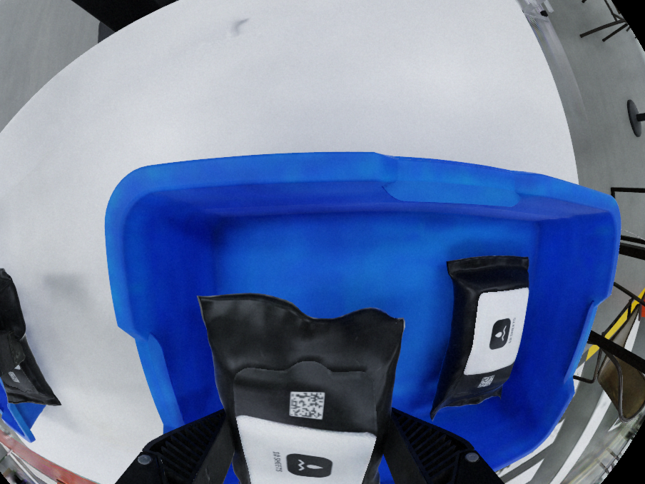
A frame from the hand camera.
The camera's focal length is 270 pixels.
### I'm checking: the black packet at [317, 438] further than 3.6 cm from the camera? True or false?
True.

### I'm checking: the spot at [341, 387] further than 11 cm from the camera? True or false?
False.

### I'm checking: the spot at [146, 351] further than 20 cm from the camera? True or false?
False.

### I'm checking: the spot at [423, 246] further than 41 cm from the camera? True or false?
False.

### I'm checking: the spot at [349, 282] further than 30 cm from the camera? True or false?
False.

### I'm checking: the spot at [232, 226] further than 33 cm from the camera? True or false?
False.

